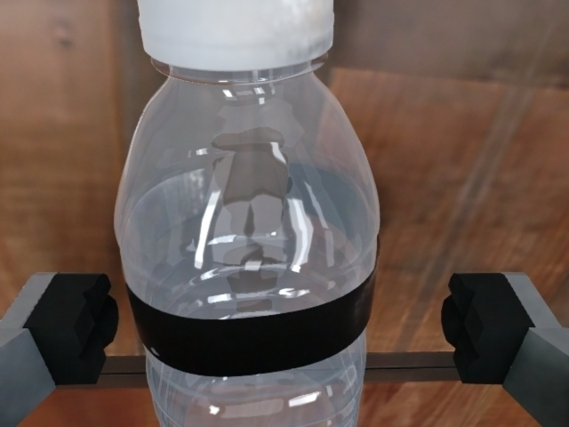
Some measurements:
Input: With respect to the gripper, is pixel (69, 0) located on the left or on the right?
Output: Left
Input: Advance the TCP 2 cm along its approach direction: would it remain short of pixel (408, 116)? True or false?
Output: True
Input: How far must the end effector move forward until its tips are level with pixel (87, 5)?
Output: 3.1 cm
